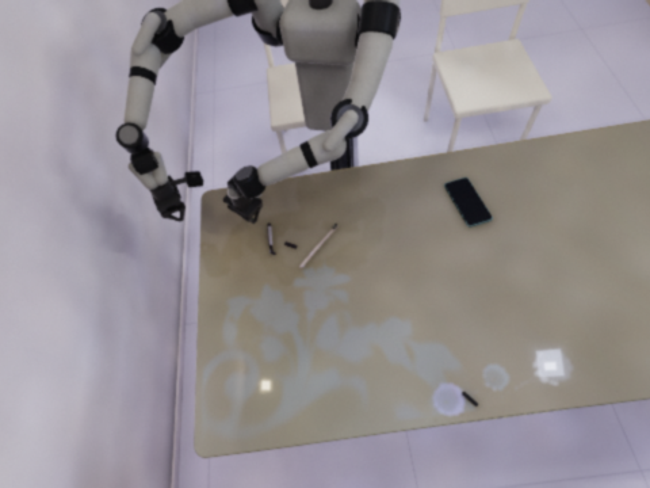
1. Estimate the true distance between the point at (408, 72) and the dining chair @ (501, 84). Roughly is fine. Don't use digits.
eighty-nine centimetres
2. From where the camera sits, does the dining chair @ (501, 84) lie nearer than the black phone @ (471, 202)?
no
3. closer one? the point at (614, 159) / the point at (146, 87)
the point at (146, 87)
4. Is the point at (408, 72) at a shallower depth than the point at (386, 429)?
no
